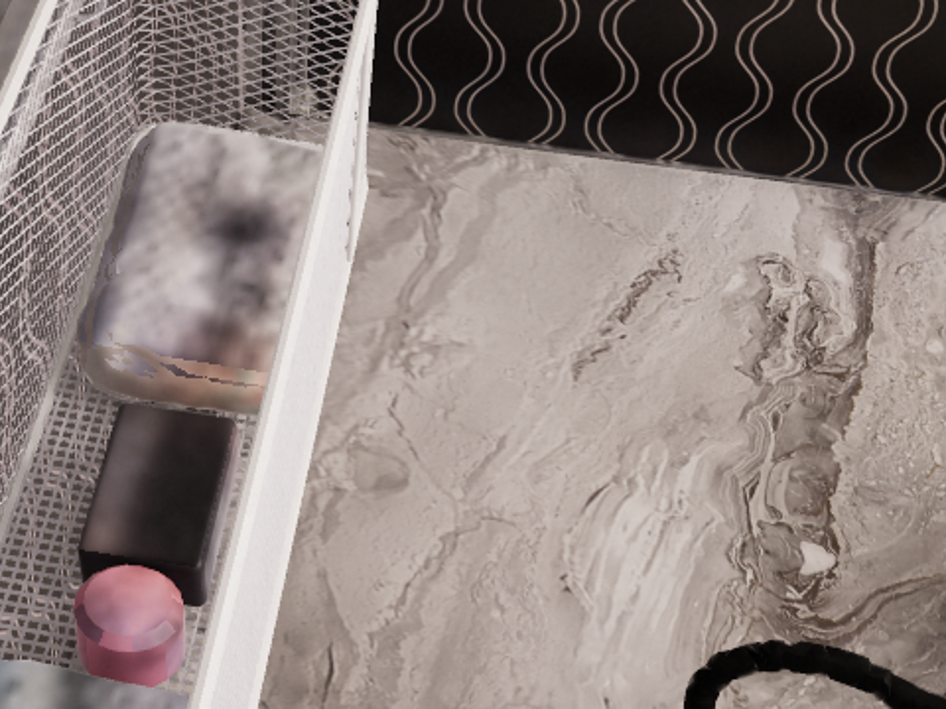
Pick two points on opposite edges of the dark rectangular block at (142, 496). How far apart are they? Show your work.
True size ≈ 3.8 cm
Edges: (95, 485), (226, 516)
Size in pixels = √((226 - 95)² + (516 - 485)²) = 135 px
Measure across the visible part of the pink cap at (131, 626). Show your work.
True size ≈ 2.9 cm
Edges: (75, 626), (185, 626)
Size in pixels = 185 - 75 = 110 px
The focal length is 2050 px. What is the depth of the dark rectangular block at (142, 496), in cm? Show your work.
Depth = focal length × true size / size in pixels = 2050 × 3.8 / 135 = 57.7 cm
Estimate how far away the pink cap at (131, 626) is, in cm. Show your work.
Depth = focal length × true size / size in pixels = 2050 × 2.9 / 110 = 54.0 cm
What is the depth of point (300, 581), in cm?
97.7
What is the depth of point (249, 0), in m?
1.219
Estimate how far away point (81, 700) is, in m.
0.520
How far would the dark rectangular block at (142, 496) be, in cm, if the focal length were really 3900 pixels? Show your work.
Depth = focal length × true size / size in pixels = 3900 × 3.8 / 135 = 109.8 cm
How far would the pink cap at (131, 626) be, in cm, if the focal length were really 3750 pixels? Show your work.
Depth = focal length × true size / size in pixels = 3750 × 2.9 / 110 = 98.9 cm
